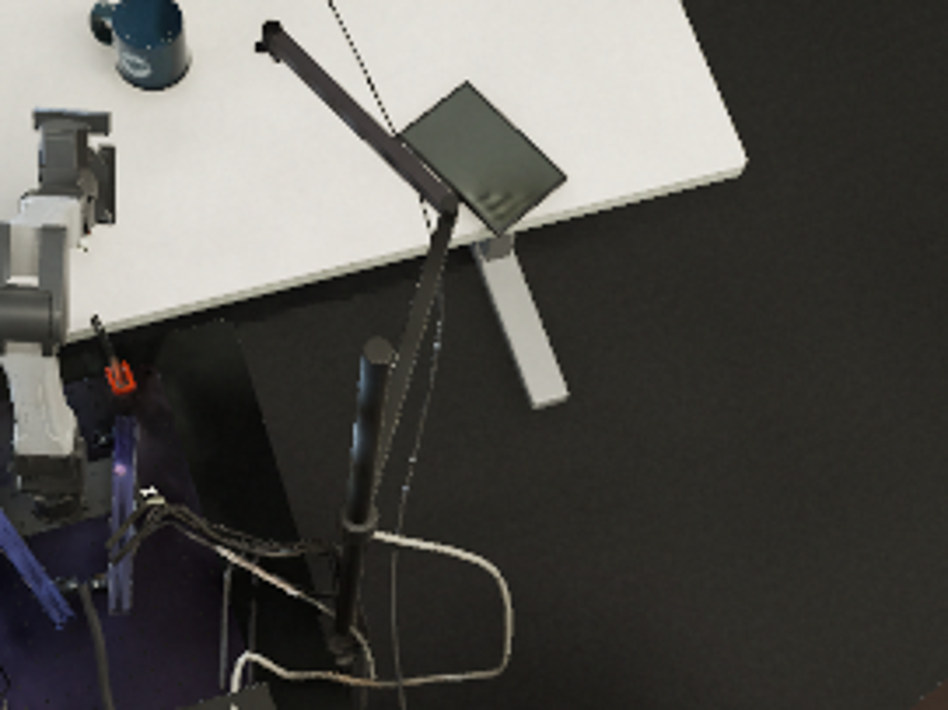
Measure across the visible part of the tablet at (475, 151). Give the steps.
Real size: about 20.5 cm
Opposite edges: (430, 108), (534, 208)
Size in pixels = sqrt((534 - 430)^2 + (208 - 108)^2) = 144 px
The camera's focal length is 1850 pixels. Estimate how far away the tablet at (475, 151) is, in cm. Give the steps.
Distance = focal length * real size / size in pixels = 1850 * 20.5 / 144 = 263.4 cm
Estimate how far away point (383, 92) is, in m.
2.57
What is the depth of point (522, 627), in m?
3.22
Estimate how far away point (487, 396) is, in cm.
335.7
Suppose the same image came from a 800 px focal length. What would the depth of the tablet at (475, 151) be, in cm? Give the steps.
Distance = focal length * real size / size in pixels = 800 * 20.5 / 144 = 113.9 cm
